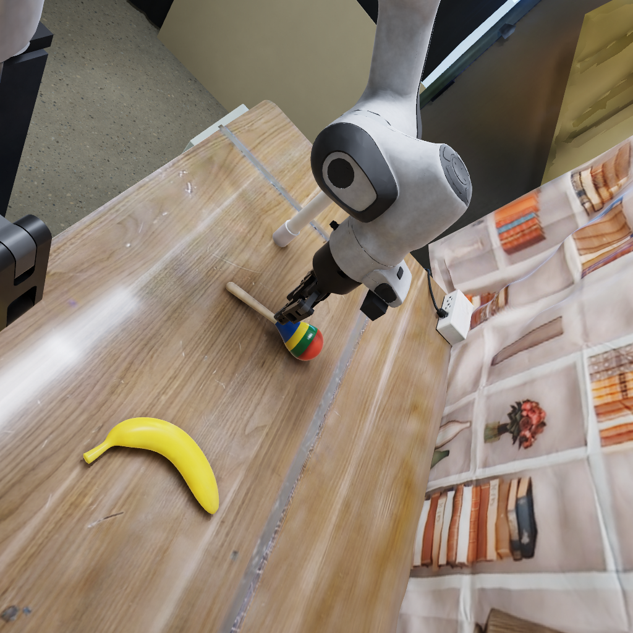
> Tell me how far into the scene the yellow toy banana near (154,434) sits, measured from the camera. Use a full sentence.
The camera sees the yellow toy banana near (154,434) at a depth of 0.528 m.
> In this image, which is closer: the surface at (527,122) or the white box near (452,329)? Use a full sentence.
Between the surface at (527,122) and the white box near (452,329), the one that comes first in depth is the white box near (452,329).
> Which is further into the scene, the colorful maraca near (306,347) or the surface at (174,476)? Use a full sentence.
Measured from the camera, the farther of the colorful maraca near (306,347) and the surface at (174,476) is the colorful maraca near (306,347).
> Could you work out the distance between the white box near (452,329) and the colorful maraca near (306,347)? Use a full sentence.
From the white box near (452,329) to the colorful maraca near (306,347) it is 0.486 m.
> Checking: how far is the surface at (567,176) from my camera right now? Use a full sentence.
The distance from the camera to the surface at (567,176) is 1.120 m.
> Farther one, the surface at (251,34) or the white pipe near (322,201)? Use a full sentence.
Seen from the camera, of the surface at (251,34) and the white pipe near (322,201) the further one is the surface at (251,34).
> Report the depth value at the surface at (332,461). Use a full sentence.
From where the picture was taken, the surface at (332,461) is about 0.725 m away.
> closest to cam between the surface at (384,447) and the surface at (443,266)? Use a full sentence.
Between the surface at (384,447) and the surface at (443,266), the lens is nearest to the surface at (384,447).
